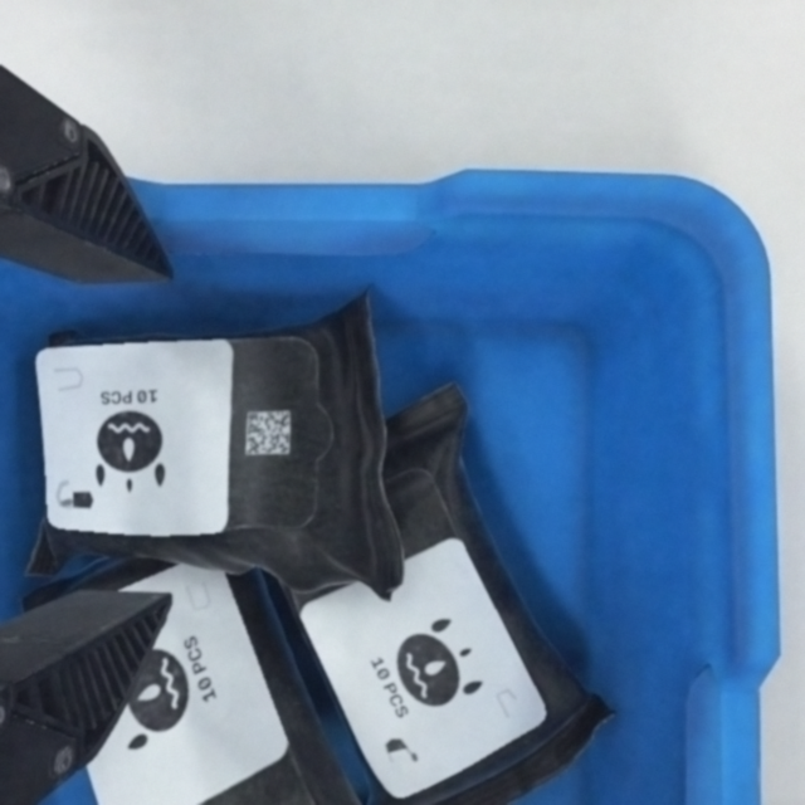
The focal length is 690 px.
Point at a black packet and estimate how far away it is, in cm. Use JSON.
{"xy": [228, 455], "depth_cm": 18.9}
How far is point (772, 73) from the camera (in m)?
0.244
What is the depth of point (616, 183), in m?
0.166
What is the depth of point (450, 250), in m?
0.188
